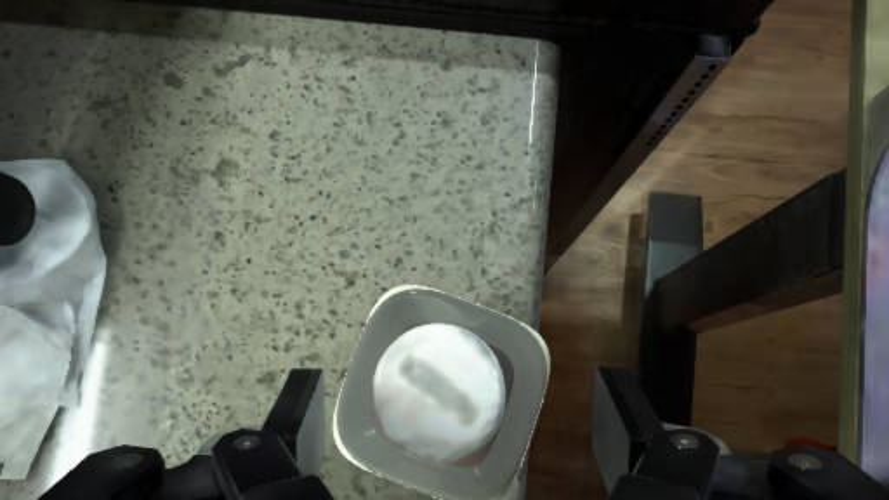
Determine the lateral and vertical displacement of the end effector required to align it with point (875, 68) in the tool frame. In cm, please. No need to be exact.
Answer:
right: 25, up: 7
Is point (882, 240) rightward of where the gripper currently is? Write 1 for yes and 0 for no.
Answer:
1
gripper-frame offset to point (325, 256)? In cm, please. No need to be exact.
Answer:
left: 6, down: 2, forward: 22
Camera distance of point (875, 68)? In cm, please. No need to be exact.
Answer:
47
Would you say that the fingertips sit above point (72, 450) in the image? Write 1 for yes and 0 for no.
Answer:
1
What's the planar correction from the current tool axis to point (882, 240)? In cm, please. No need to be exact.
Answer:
right: 24, down: 2
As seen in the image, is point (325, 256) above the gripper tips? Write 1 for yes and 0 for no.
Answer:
1
